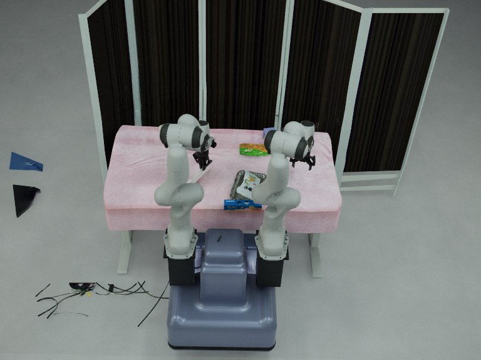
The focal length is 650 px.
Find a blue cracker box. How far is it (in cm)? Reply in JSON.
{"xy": [230, 205], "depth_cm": 367.2}
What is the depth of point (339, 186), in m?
4.76
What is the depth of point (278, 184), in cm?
315.7
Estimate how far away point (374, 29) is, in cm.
387.5
